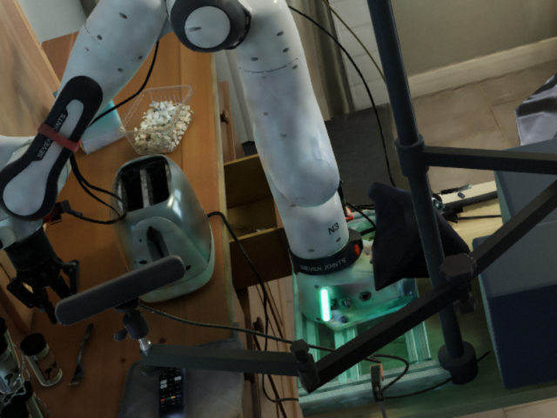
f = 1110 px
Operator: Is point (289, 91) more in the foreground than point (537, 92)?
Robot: Yep.
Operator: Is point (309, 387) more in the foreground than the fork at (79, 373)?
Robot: Yep.
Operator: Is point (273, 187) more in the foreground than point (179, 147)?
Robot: Yep.
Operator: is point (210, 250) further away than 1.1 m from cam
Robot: Yep.
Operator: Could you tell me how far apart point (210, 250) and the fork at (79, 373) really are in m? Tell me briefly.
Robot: 0.33 m
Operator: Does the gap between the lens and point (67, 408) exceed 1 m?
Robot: Yep.
